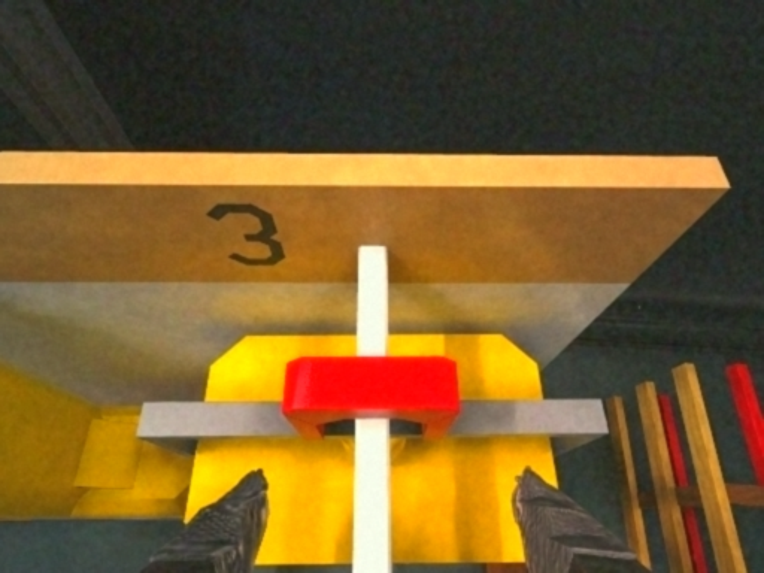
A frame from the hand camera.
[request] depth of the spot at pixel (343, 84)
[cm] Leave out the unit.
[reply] 18.1
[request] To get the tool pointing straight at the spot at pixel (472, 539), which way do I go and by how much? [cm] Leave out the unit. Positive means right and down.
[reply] [2.7, 4.1]
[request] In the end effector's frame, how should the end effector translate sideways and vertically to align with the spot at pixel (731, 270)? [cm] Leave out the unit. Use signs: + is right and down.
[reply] [20.8, 3.2]
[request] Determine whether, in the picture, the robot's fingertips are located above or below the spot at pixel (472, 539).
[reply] above
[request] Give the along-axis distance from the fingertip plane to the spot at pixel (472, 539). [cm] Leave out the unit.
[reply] 0.8
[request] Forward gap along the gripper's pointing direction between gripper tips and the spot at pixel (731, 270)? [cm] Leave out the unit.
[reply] 16.8
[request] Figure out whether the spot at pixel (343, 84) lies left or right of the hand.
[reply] left
